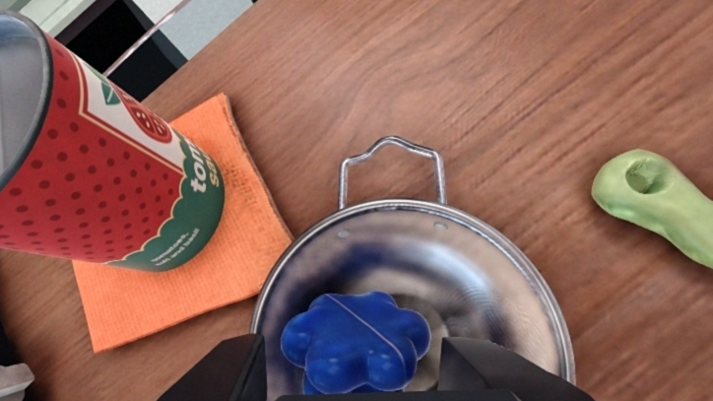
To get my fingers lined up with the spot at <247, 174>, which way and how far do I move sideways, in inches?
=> left: 1.8 inches
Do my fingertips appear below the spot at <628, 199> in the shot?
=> yes
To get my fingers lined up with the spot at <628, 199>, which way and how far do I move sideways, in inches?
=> right: 3.5 inches
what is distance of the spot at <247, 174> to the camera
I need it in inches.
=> 6.4 inches
